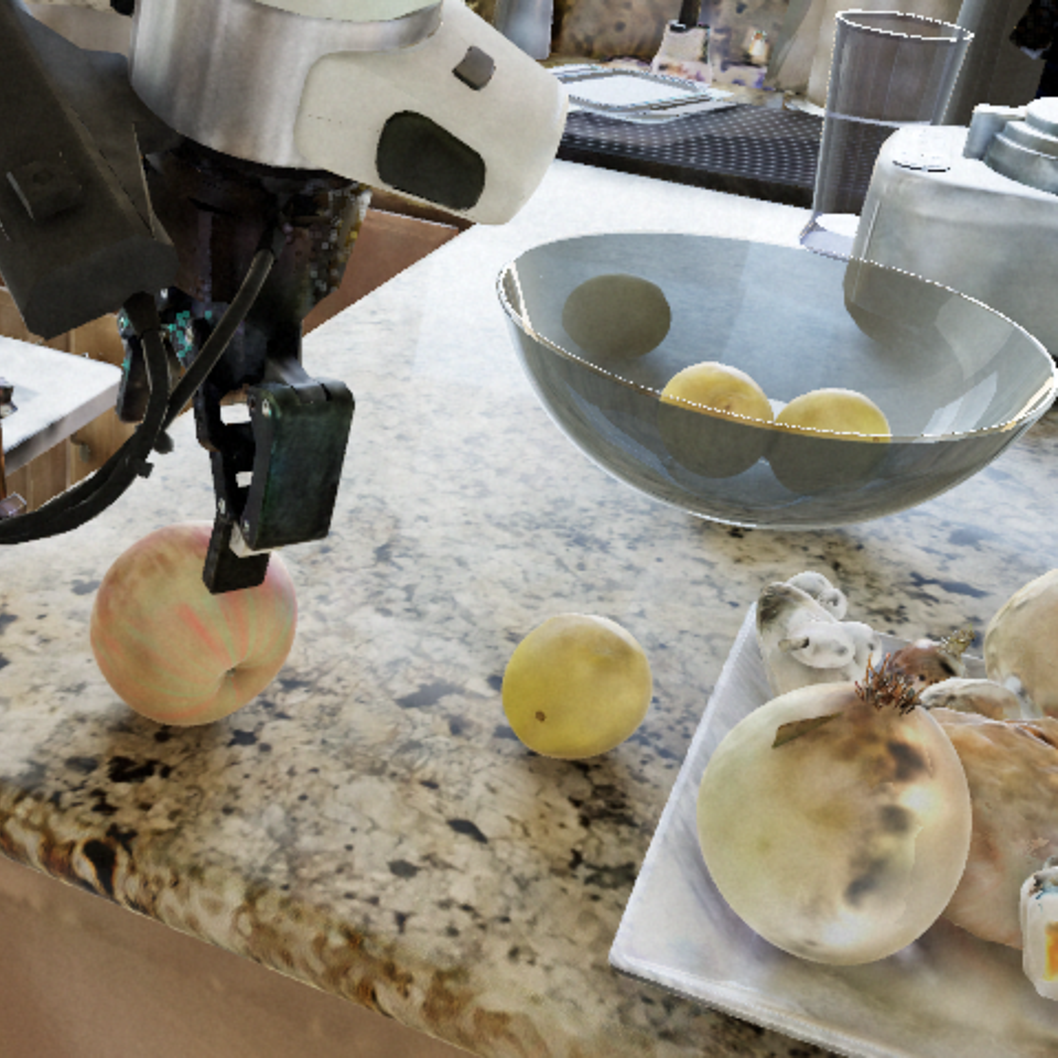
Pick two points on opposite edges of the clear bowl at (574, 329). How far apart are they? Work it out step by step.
Actual span: about 25.0 cm
Opposite edges: (511, 345), (1031, 425)
Apparent span = sqrt((1031 - 511)^2 + (425 - 345)^2) = 526 px
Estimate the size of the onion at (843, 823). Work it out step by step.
Actual span: about 8.9 cm
Opposite edges: (782, 694), (902, 947)
Apparent span = sqrt((902 - 782)^2 + (947 - 694)^2) = 280 px
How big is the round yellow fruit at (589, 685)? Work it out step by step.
Actual span: about 6.0 cm
Opposite edges: (502, 685), (651, 685)
Apparent span = 651 - 502 = 149 px
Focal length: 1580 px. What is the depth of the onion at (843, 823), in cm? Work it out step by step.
Depth = focal length * actual span / apparent span = 1580 * 8.9 / 280 = 50.2 cm
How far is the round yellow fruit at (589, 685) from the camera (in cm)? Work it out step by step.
Depth = focal length * actual span / apparent span = 1580 * 6.0 / 149 = 63.6 cm
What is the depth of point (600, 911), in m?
0.568
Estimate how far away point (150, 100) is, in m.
0.452
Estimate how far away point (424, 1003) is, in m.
0.535
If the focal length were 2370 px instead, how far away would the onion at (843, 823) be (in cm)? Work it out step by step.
Depth = focal length * actual span / apparent span = 2370 * 8.9 / 280 = 75.3 cm
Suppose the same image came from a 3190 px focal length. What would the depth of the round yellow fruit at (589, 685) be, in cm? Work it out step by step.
Depth = focal length * actual span / apparent span = 3190 * 6.0 / 149 = 128.5 cm
